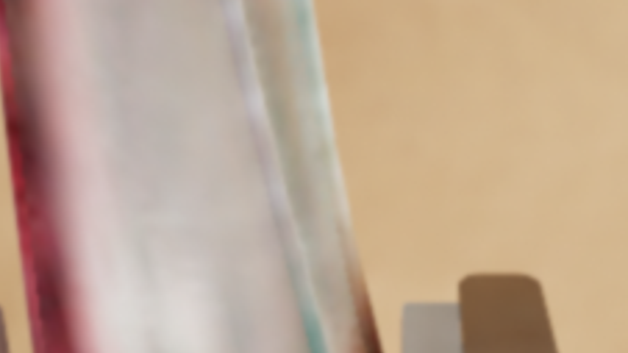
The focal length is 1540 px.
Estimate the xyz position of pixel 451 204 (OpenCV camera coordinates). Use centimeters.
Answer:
(2.9, 0.6, 32.5)

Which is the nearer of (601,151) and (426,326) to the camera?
(426,326)

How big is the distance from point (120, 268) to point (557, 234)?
25.7cm

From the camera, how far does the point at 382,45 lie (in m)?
0.311

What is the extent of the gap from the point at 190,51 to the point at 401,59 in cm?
24.1

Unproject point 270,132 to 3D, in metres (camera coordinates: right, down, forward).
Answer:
(-0.002, -0.002, 0.077)

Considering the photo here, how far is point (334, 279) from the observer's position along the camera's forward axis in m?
0.083

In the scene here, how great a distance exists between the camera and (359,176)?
321mm

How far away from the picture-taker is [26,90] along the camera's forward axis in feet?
0.245

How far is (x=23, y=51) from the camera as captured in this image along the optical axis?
0.074 meters

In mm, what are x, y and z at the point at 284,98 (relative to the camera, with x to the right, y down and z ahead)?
(-1, -4, 77)

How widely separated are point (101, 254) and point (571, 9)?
24.3 centimetres

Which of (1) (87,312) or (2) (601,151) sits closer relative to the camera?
(1) (87,312)

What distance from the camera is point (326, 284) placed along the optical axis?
83 mm

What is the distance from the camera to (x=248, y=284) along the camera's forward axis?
81 millimetres

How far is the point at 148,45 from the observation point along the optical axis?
0.074 meters

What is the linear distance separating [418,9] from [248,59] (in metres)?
0.238

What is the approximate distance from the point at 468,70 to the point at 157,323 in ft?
0.780

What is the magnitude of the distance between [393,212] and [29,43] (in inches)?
9.97

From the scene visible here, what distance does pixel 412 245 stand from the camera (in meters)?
0.328
